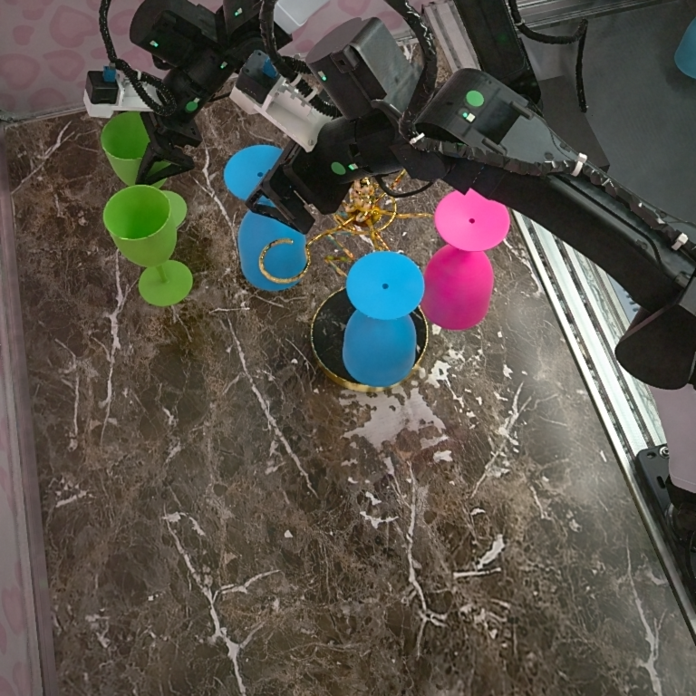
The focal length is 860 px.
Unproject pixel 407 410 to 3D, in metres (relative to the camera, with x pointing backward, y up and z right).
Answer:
(-1.105, -0.079, 0.076)

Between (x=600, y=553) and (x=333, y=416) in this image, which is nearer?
(x=600, y=553)

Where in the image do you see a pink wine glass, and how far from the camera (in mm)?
(474, 220), 867 mm

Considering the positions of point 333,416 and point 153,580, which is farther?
point 333,416

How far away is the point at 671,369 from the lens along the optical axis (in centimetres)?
71.0

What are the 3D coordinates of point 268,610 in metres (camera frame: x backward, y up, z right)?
(-0.995, -0.302, -0.091)

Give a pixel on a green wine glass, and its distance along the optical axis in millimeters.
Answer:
[146, 210], 1112 millimeters

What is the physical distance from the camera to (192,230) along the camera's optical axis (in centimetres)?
123.9

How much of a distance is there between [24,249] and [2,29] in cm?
33.4

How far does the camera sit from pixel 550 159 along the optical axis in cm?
66.5

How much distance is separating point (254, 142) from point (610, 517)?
0.74 metres

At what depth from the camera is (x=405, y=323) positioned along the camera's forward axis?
90.3 cm

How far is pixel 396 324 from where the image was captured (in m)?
0.89

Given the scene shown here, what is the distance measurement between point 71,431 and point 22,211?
14.45 inches

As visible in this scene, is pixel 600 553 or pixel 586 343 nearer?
pixel 600 553

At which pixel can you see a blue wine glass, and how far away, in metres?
(388, 361), 0.913 metres

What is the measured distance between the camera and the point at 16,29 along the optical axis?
4.192 feet

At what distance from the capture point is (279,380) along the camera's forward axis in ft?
3.70

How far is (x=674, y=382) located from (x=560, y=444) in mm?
367

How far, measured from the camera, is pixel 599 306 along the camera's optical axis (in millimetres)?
1167
